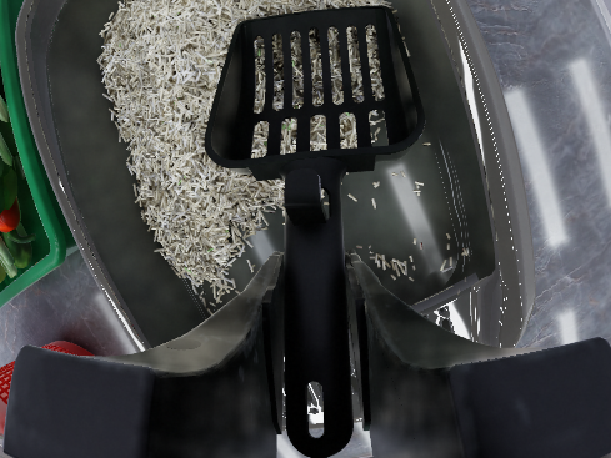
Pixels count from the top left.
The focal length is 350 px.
From where the camera stands, is the black litter scoop at pixel x=314, y=315 or point x=567, y=197 closer? The black litter scoop at pixel x=314, y=315
Would point x=191, y=121 be more than 13 inches from the camera in this shot? No
Compute the depth of point x=151, y=10 in camera coordinates. 8.0 inches
depth from camera for point x=442, y=127 8.4 inches
Camera-to-point x=360, y=214 range? 9.4 inches
Estimate the distance from the camera to point x=390, y=275. 9.7 inches
How far is it from the black litter scoop at pixel x=314, y=315 over to point x=570, y=256? 9.1 inches
